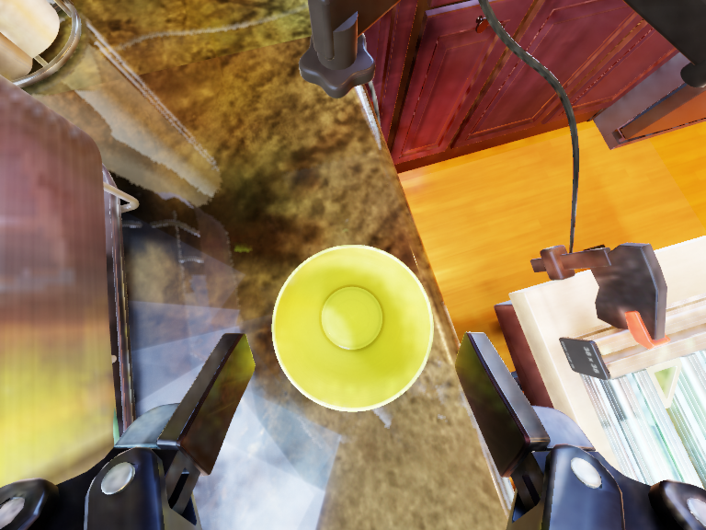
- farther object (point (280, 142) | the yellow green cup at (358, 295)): Point (280, 142)
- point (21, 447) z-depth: 0.09 m
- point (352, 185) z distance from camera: 0.22 m
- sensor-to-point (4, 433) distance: 0.09 m
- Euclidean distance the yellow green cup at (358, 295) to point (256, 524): 0.18 m
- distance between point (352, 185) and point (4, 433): 0.23 m
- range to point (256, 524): 0.17 m
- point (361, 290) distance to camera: 0.19 m
